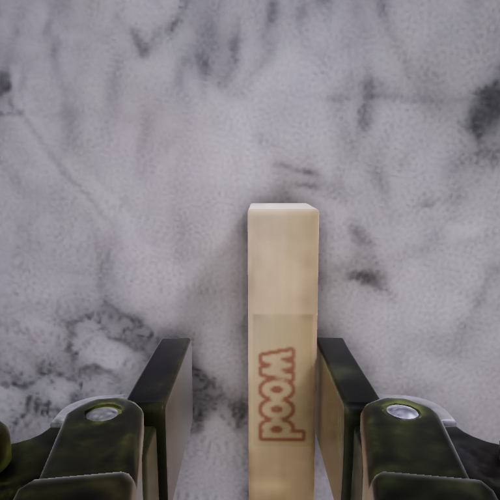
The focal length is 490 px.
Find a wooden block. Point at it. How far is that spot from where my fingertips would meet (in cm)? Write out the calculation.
Where the fingertips would meet: at (252, 377), depth ≈ 12.0 cm
Wooden block: at (289, 409), depth ≈ 10.8 cm
Ahead = object depth − fingertip depth = 10.8 − 12.0 = -1.2 cm
Right of the fingertips ≈ 0.8 cm
Down from the fingertips ≈ 0.4 cm
Total distance = √(ahead² + right² + down²) = √((-1.2)² + 0.8² + 0.4²) = 1.5 cm
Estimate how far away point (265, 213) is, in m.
0.10
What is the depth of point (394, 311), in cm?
13.0
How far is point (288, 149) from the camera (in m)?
0.12
